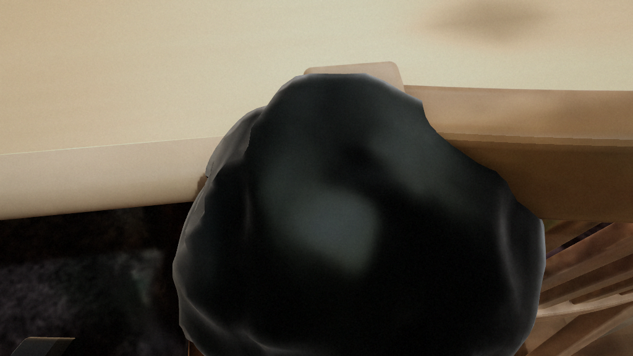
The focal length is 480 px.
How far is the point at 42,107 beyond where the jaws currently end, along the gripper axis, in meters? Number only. 0.186
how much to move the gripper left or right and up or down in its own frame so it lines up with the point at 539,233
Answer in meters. right: 0.077; down: 0.023
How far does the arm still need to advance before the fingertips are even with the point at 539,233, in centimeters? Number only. 9.4
